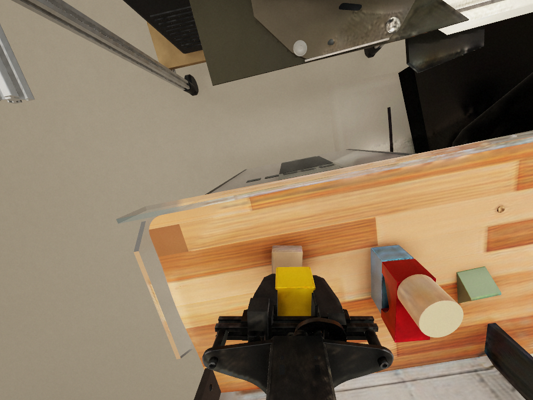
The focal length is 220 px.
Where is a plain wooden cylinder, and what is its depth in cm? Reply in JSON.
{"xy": [446, 318], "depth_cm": 14.4}
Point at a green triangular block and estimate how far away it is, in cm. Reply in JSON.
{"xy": [474, 281], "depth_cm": 22.8}
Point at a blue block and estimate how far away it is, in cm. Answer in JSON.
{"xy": [395, 252], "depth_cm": 21.1}
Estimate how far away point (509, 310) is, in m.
0.249
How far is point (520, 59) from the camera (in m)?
0.346
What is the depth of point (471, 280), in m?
0.229
